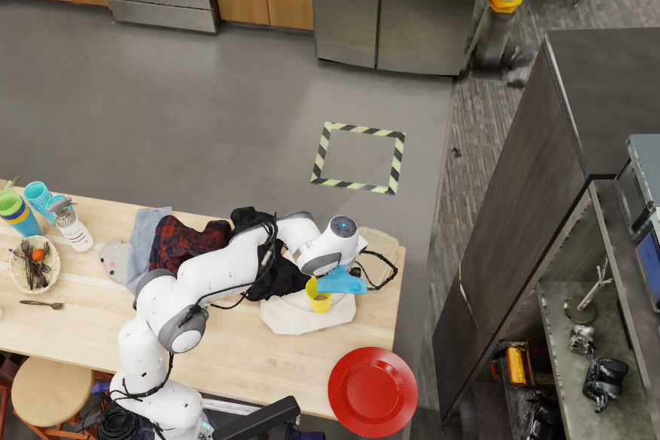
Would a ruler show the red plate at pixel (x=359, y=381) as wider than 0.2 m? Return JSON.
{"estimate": true}
